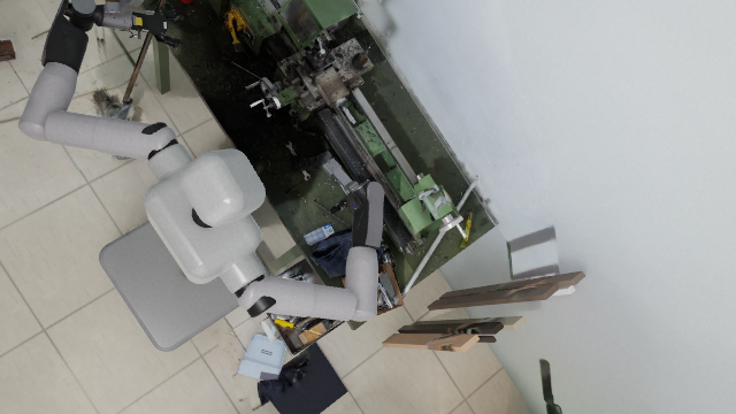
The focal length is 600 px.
Depth to the open tool drawer @ (x=292, y=347), please.
~6.6 ft
How far do you reckon the brown parts box @ (x=390, y=273) is from the lathe carriage @ (x=307, y=70)?
~2.3 ft
What's the depth to the brown parts box @ (x=390, y=273)?
~6.4 ft
The spot at pixel (x=193, y=412) is it farther from camera than the lathe carriage @ (x=307, y=70)?
yes
Quick sanity check: the green tailstock @ (x=421, y=209) more than 4 ft out from the camera?
yes
